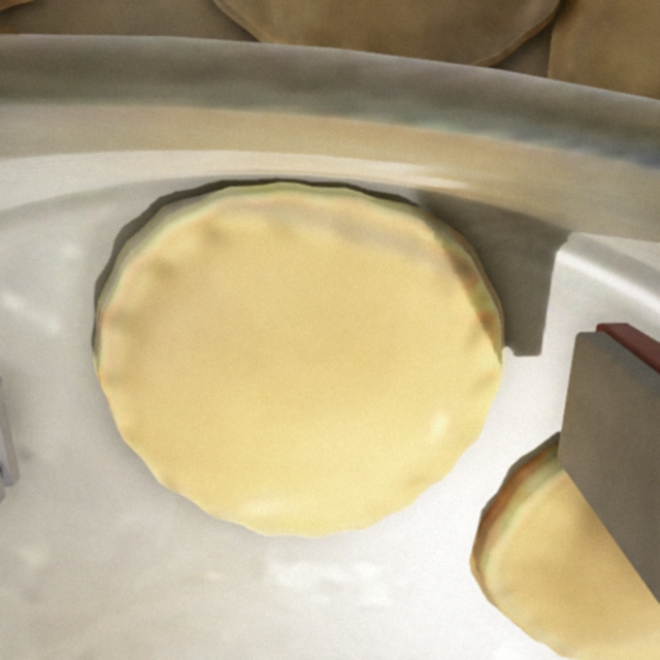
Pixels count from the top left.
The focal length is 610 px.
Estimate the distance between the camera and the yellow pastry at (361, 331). 7.6 centimetres
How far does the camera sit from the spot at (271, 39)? 8.5 centimetres
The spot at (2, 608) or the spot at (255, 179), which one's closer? The spot at (255, 179)
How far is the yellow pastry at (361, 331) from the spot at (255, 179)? 2.3 centimetres
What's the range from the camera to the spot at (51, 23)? 8.7 centimetres
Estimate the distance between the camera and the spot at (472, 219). 8.0 centimetres
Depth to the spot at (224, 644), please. 10.5 centimetres
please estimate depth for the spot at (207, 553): 9.8 centimetres
